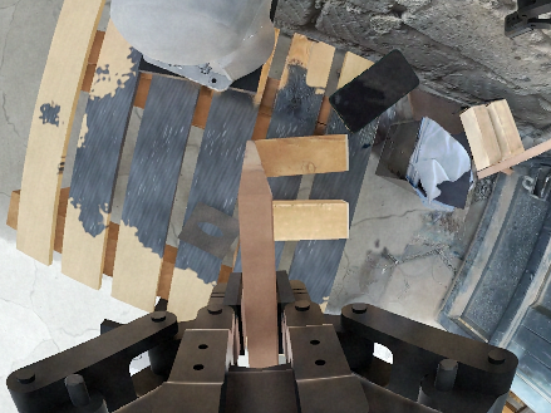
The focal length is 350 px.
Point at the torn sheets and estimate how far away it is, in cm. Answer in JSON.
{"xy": [458, 190], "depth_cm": 81.3}
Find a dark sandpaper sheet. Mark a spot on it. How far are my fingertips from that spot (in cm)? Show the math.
Where the fingertips would meet: at (259, 297), depth ≈ 14.5 cm
Dark sandpaper sheet: at (205, 215), depth ≈ 59.8 cm
Ahead = object depth − fingertip depth = 59.8 − 14.5 = 45.3 cm
Right of the fingertips ≈ -10.9 cm
Down from the fingertips ≈ 2.6 cm
Straight-line distance = √(ahead² + right² + down²) = √(45.3² + (-10.9)² + 2.6²) = 46.7 cm
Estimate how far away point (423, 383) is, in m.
0.070
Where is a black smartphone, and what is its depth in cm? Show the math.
Position in the image: (358, 113)
Opposite edges: (361, 72), (387, 109)
Size in the image = √((387 − 361)² + (109 − 72)²) = 45 px
Actual size ≈ 8.1 cm
Distance from the camera = focal length × actual size / size in the image = 350 × 8.1 / 45 = 63.0 cm
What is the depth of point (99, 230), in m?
0.590
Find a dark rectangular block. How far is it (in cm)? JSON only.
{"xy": [402, 133], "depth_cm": 91.1}
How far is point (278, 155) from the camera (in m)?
0.548
